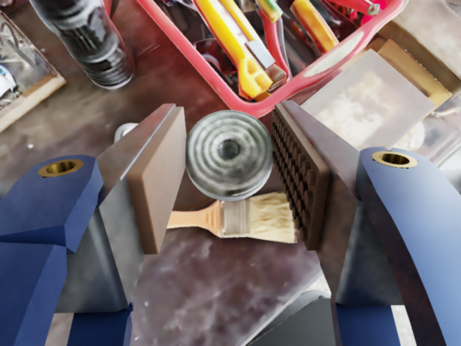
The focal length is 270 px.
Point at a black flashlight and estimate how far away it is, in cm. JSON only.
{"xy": [92, 24], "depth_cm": 22.9}
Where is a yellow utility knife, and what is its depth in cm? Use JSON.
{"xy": [224, 12], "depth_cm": 25.8}
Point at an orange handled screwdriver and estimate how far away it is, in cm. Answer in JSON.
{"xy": [307, 10], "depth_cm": 27.8}
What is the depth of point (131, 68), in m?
0.314
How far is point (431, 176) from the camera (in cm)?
3.5
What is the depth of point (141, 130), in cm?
7.0
